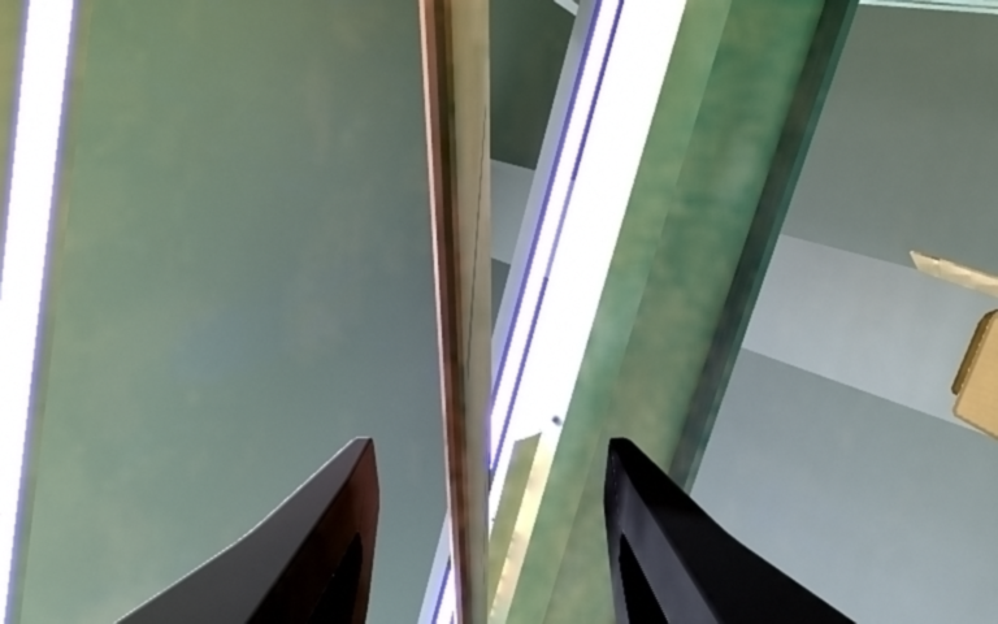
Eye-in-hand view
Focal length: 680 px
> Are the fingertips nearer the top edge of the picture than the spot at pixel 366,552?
Yes.
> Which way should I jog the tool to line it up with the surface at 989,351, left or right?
It's right for the surface at 989,351.
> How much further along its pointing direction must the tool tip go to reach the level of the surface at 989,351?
Approximately 22.3 cm.
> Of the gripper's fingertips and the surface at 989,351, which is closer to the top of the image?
The surface at 989,351 is closer to the top edge than the gripper's fingertips.
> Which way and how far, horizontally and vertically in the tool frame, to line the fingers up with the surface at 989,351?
Shift 26.8 cm right and 12.5 cm down.
